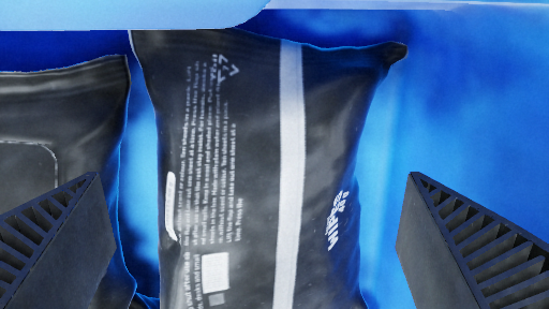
**Estimate the depth separation of the spot at pixel (189, 280) relative to the spot at pixel (545, 202). Use a full sentence.**
The camera's distance to the spot at pixel (189, 280) is greater than its distance to the spot at pixel (545, 202) by 3.4 cm.

**nearer the camera? the spot at pixel (36, 290) or the spot at pixel (186, 190)
Use a full sentence.**
Measured from the camera, the closer of the spot at pixel (36, 290) and the spot at pixel (186, 190) is the spot at pixel (36, 290).

**What's the range from the camera to the spot at pixel (29, 28)? Use a full sentence.**
The spot at pixel (29, 28) appears at a camera distance of 7.6 cm.

**So how far away from us is the spot at pixel (49, 199) in this picture? Use a full sentence.**
Looking through the camera, the spot at pixel (49, 199) is about 10.4 cm away.

**If I'm looking through this camera, how far away is the spot at pixel (472, 246)? Use a full sentence.**
The camera's distance to the spot at pixel (472, 246) comes out to 9.2 cm.

**Could you work out the distance between the spot at pixel (186, 190) and the spot at pixel (545, 202)? Use a full sentence.**
The Euclidean distance from the spot at pixel (186, 190) to the spot at pixel (545, 202) measures 9.6 cm.

